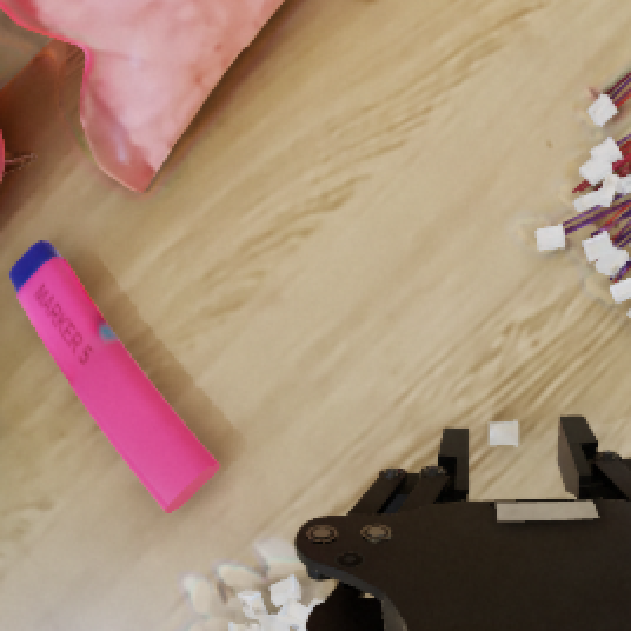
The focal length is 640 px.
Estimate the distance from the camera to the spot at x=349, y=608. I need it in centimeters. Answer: approx. 12.8 cm
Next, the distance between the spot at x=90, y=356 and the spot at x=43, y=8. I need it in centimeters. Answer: approx. 12.4 cm
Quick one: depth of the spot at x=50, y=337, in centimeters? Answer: approx. 22.6 cm
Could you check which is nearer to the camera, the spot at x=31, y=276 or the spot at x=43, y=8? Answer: the spot at x=43, y=8
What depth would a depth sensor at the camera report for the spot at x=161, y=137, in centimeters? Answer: approx. 22.8 cm
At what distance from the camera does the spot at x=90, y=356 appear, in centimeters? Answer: approx. 22.1 cm
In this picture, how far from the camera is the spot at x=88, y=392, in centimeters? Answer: approx. 21.9 cm
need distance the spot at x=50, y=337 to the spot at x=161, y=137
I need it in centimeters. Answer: approx. 8.5 cm
